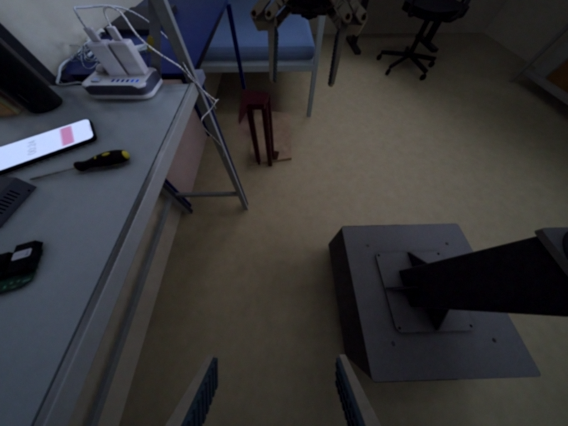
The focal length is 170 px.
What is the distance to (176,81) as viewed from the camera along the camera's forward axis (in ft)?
3.295

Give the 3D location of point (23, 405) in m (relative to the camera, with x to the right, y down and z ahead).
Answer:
(-0.248, 0.183, 0.159)

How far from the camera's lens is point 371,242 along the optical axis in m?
0.681

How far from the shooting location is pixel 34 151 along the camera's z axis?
0.990 ft

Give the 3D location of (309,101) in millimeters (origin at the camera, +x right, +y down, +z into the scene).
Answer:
(218, -940, 1407)

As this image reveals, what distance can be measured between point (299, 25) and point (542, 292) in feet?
6.264

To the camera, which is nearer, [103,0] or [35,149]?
[35,149]

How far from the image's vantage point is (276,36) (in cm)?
21.6

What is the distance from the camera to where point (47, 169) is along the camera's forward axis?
29.4cm

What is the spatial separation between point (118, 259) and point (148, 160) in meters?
0.180

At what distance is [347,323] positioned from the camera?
66.6cm

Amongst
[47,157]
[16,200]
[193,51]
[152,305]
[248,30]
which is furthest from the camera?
[248,30]

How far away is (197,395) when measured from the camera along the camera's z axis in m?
0.086

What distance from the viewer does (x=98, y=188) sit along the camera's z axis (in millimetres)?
275

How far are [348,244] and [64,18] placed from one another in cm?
115.4

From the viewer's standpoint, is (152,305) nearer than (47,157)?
No

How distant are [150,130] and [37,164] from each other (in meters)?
0.193
